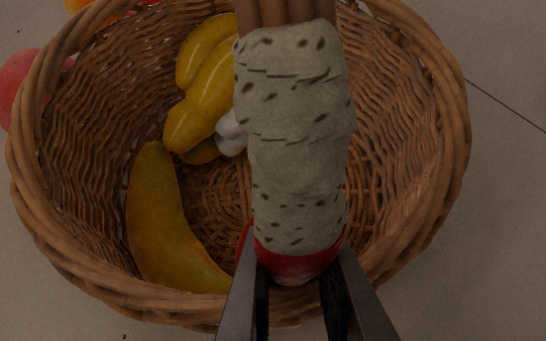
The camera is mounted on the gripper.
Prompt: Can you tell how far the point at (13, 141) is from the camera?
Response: 191 millimetres

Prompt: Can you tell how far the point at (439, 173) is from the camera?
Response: 187 millimetres

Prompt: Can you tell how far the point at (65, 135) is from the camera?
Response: 234 millimetres

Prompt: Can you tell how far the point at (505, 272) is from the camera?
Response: 284 millimetres

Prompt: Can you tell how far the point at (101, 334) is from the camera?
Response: 272 millimetres

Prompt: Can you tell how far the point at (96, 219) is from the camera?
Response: 255 millimetres

